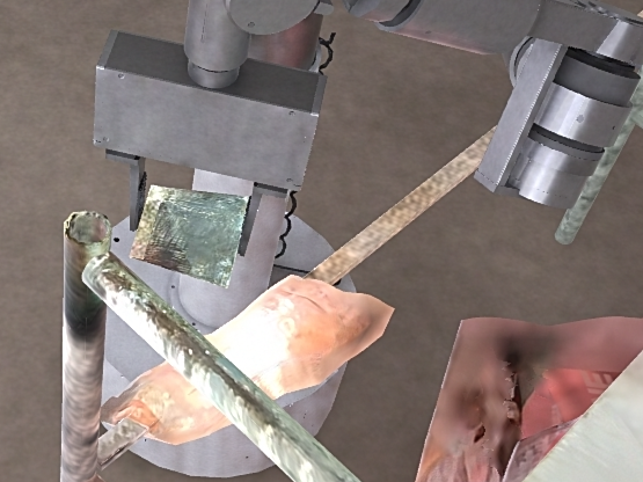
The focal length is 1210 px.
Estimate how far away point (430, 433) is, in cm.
212.2
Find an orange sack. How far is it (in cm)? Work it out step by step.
Position in the image: (296, 340)
Edges: (272, 286), (334, 370)
Size in the image = √((334 − 272)² + (370 − 286)²) = 104 px
Real size ≈ 14.1 cm
Distance from the camera = focal length × real size / size in the image = 1210 × 14.1 / 104 = 164.0 cm
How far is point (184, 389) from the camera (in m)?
1.522
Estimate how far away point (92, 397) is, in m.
1.300
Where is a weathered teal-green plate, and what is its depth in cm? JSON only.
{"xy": [191, 221], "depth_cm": 103.7}
